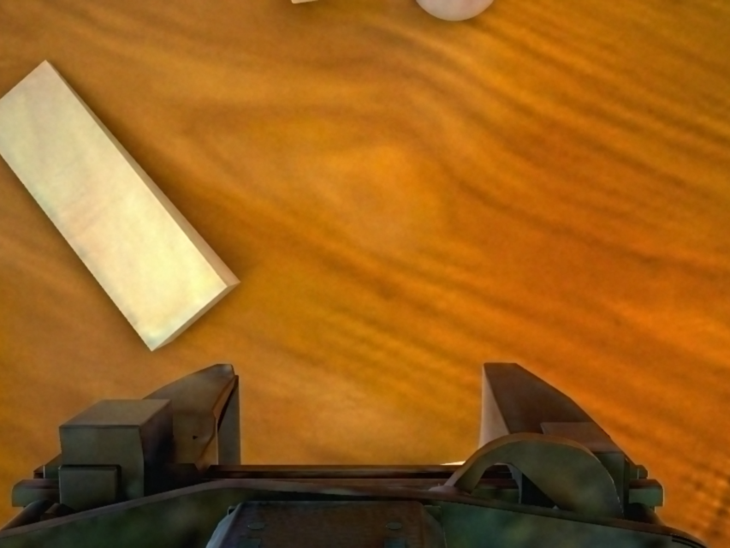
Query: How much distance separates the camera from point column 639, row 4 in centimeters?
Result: 21.9 cm
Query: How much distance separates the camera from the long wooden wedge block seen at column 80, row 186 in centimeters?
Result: 21.6 cm
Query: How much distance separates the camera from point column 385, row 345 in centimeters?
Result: 22.6 cm
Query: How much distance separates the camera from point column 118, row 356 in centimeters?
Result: 22.8 cm
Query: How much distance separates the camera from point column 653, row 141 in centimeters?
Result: 22.1 cm
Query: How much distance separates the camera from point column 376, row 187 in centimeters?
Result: 22.4 cm
